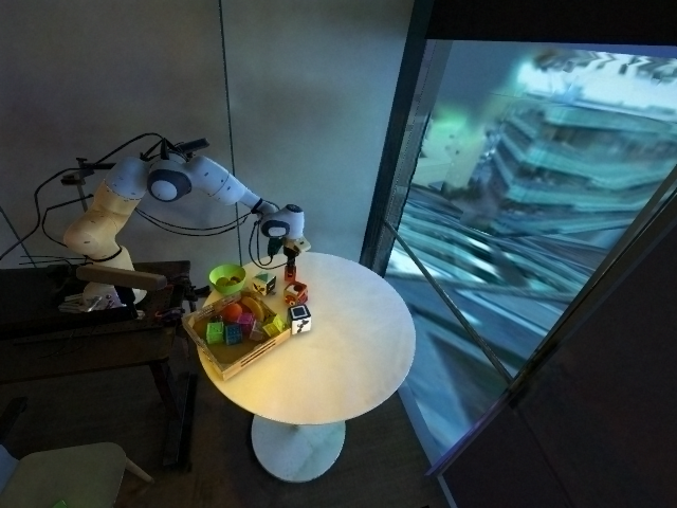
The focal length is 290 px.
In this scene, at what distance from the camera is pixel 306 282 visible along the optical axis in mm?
1408

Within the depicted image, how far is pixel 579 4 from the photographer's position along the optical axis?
2.933ft

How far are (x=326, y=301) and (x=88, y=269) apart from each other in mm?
882

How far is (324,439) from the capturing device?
178.7 centimetres

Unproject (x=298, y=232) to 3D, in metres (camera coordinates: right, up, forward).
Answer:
(-0.167, 0.091, 1.204)

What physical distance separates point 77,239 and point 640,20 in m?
1.718

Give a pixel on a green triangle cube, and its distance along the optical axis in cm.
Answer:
(259, 286), 126.2 cm

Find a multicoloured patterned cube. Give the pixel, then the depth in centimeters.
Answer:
(295, 290), 122.9 centimeters

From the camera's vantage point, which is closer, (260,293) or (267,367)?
(267,367)

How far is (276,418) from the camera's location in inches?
34.72

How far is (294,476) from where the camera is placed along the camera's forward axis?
5.298 feet

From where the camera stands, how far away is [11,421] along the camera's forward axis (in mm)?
1583

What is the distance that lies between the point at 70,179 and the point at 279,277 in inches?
36.23

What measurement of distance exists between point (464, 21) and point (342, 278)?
4.461 feet

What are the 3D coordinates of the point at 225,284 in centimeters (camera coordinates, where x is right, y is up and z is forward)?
(-49.1, -13.1, 124.6)

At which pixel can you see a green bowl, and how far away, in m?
[215,274], 1.279 m

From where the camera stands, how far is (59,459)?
48.21 inches

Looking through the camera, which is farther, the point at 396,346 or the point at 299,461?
the point at 299,461

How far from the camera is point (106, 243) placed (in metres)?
0.963

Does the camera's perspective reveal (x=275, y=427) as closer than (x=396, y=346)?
No
